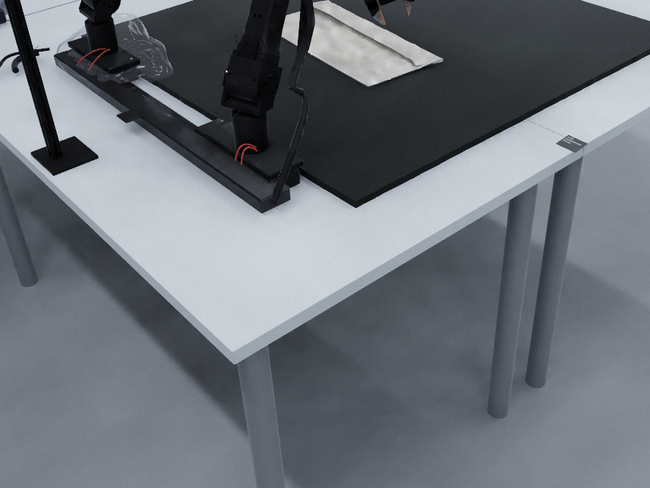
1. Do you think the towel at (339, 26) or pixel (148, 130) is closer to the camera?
Pixel (148, 130).
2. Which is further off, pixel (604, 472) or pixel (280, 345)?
Pixel (280, 345).
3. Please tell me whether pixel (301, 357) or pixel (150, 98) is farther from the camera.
Pixel (301, 357).
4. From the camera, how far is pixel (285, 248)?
1.26 m.
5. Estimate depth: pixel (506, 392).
1.84 m.
